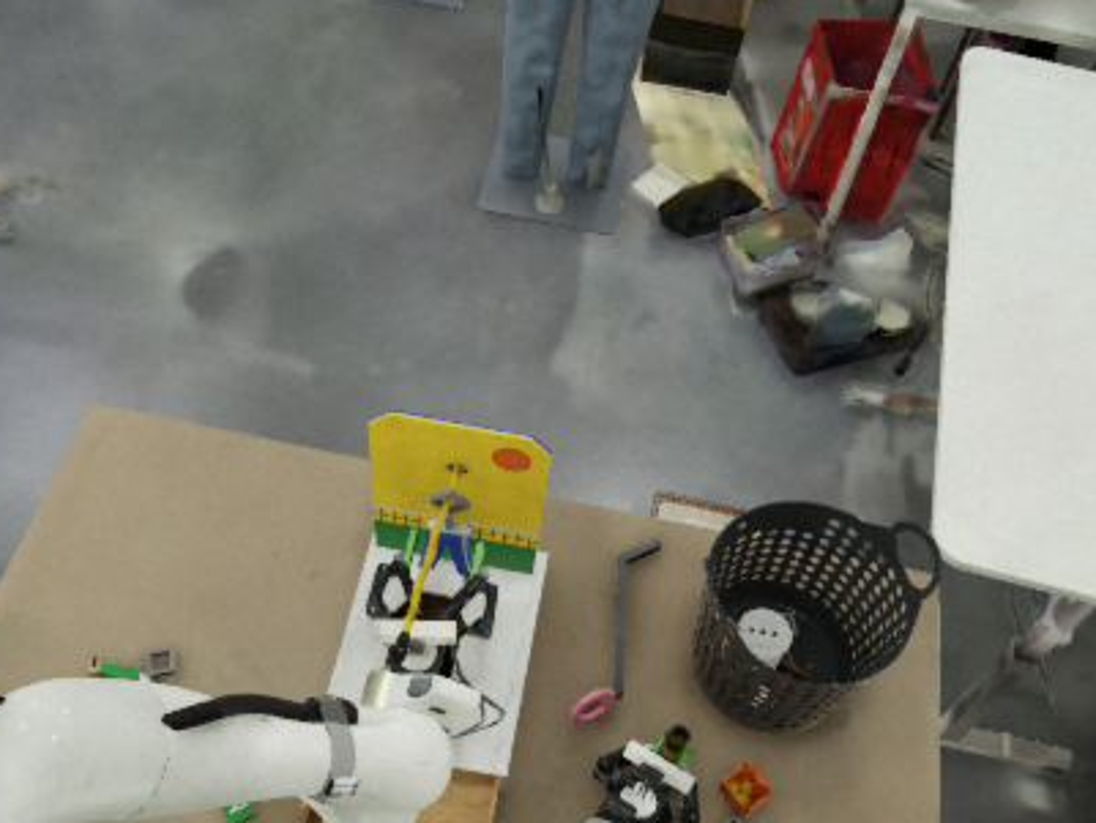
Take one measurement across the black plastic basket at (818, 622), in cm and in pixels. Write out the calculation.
True size ≈ 28.3 cm
Edges: (789, 734), (833, 508)
Size in the image = √((833 − 789)² + (734 − 508)²) = 230 px
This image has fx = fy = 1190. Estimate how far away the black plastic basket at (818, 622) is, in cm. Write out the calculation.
Distance from the camera = focal length × true size / size in the image = 1190 × 28.3 / 230 = 146.4 cm
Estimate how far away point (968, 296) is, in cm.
196.2
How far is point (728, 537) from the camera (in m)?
1.455
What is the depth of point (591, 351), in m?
2.973
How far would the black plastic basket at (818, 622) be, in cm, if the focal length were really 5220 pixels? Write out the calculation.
Distance from the camera = focal length × true size / size in the image = 5220 × 28.3 / 230 = 642.3 cm
